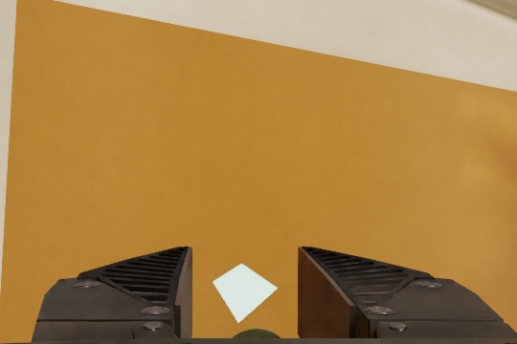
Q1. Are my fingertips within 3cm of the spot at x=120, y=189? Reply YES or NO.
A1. NO

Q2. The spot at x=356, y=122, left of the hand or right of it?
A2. right

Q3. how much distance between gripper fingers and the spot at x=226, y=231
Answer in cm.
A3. ~2cm

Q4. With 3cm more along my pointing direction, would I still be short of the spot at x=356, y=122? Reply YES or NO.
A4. NO

